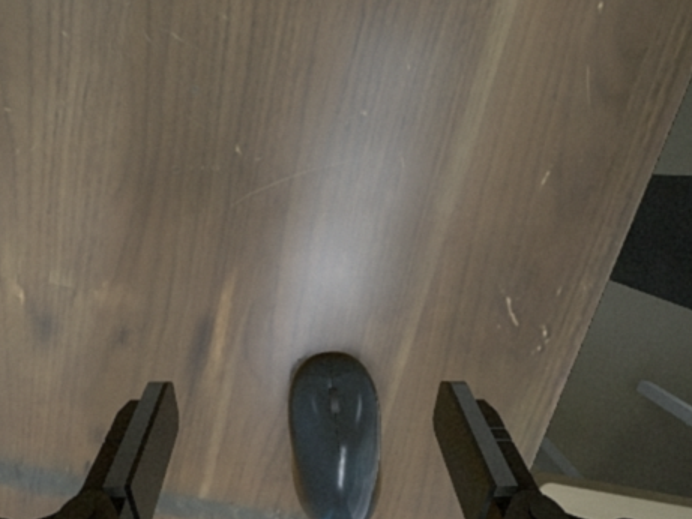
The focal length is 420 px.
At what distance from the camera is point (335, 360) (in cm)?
26.2

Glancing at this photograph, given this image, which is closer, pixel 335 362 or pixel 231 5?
pixel 231 5

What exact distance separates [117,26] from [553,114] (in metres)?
0.245

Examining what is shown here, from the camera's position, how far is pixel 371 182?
250mm

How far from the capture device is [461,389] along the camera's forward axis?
0.432 ft

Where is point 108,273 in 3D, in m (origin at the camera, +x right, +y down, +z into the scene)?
(-0.146, 0.009, 0.241)

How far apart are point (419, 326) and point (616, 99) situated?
6.67 inches

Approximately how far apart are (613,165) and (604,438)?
55.78 inches

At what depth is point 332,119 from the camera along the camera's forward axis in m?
0.239

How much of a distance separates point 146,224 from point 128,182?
26 mm

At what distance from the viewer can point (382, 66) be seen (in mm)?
237

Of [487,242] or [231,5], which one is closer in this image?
[231,5]

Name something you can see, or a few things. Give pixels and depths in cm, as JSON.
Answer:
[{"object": "black computer mouse", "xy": [326, 464], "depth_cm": 24.2}]

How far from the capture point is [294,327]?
0.866 feet

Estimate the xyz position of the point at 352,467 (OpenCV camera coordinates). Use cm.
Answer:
(0.2, 12.0, 24.3)

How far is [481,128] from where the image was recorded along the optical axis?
252 mm

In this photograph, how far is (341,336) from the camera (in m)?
0.269

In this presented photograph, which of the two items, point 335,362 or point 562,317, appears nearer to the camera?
point 335,362
